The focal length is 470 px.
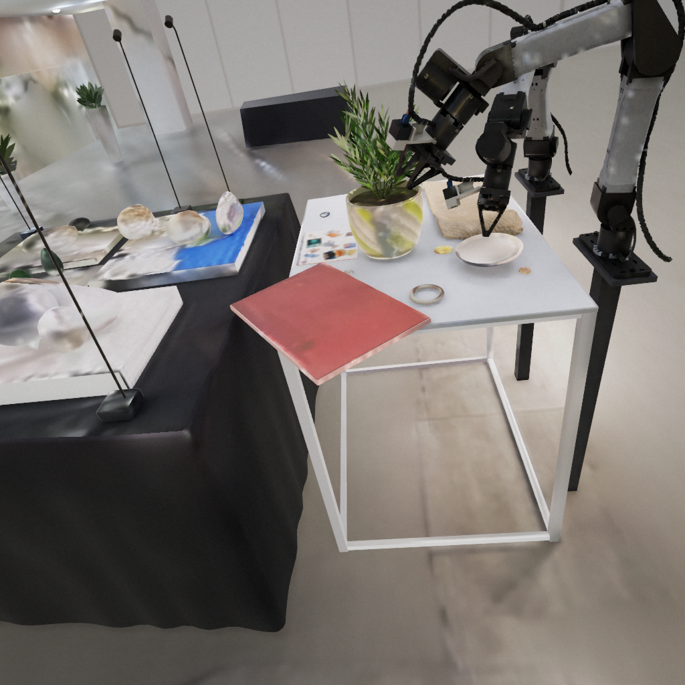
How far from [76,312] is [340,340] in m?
0.522

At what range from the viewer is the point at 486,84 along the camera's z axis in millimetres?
823

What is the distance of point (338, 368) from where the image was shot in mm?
815

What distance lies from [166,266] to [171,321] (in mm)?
258

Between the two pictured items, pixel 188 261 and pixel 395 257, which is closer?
pixel 395 257

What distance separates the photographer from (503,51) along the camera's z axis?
0.801 metres

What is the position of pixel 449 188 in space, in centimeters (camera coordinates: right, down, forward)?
(24.3, -35.1, 107.2)

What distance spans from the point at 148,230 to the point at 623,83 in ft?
4.402

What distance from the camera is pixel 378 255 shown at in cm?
113.0

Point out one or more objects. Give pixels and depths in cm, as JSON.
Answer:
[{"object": "saucer", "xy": [490, 255], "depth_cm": 101.7}, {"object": "colourful sheet", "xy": [337, 247], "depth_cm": 125.1}, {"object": "blue white panel", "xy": [221, 235], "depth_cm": 144.4}, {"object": "red notebook", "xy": [322, 313], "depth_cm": 96.8}, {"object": "green plant", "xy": [375, 215], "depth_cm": 105.1}]

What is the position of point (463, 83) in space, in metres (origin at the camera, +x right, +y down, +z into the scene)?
(0.220, -0.472, 0.858)

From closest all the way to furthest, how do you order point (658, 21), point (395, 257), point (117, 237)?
1. point (658, 21)
2. point (395, 257)
3. point (117, 237)

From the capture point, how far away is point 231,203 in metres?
1.466

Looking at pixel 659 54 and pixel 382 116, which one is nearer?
pixel 659 54

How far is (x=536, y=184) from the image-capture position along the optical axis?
1.371m

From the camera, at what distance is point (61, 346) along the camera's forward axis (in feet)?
2.964

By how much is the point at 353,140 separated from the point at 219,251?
49.6 cm

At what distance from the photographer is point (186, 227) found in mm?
1367
